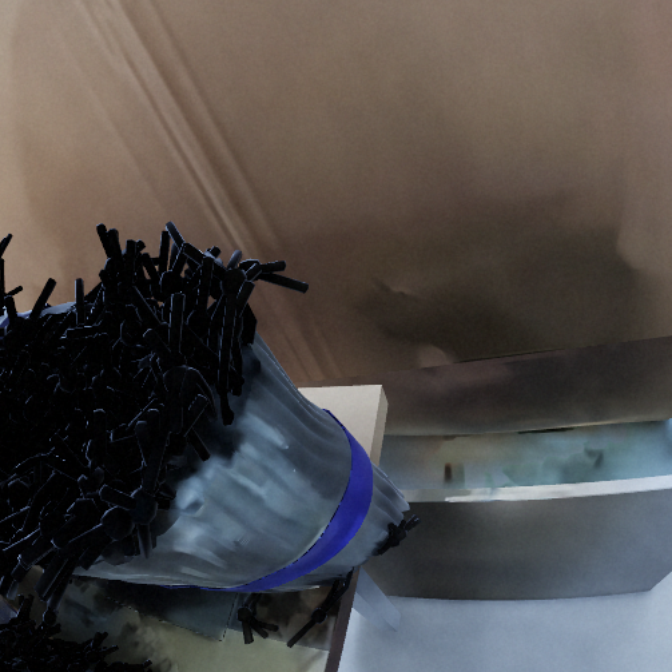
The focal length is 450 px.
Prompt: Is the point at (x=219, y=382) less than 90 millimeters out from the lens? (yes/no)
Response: no

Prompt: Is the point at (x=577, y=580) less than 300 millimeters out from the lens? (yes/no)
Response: no

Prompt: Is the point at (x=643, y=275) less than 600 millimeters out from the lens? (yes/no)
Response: yes

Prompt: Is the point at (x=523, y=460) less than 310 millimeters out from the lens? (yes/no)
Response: no

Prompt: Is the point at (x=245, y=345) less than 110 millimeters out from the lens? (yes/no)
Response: no

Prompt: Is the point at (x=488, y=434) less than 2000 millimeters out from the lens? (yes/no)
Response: yes

